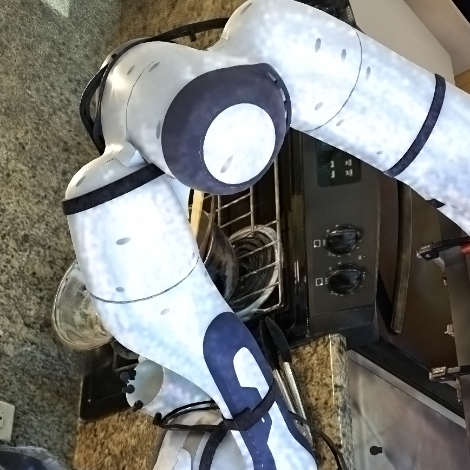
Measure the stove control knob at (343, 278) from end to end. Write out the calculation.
Physical size ≈ 5.4 cm
Opposite edges: (328, 278), (361, 278)
Size in pixels = 361 − 328 = 33 px
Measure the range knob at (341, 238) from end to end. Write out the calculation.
Physical size ≈ 5.5 cm
Opposite edges: (330, 250), (353, 228)
Size in pixels = √((353 − 330)² + (250 − 228)²) = 32 px
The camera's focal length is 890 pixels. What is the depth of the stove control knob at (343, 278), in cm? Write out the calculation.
Depth = focal length × physical size ÷ size in pixels = 890 × 5.4 ÷ 33 = 145.6 cm
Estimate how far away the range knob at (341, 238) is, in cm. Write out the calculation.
Depth = focal length × physical size ÷ size in pixels = 890 × 5.5 ÷ 32 = 153.0 cm
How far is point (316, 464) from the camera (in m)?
0.94
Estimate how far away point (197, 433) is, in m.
0.95
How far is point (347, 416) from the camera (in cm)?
136.6
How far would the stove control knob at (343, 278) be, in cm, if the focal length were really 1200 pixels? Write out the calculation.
Depth = focal length × physical size ÷ size in pixels = 1200 × 5.4 ÷ 33 = 196.4 cm
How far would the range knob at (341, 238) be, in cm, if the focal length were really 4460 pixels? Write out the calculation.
Depth = focal length × physical size ÷ size in pixels = 4460 × 5.5 ÷ 32 = 766.6 cm
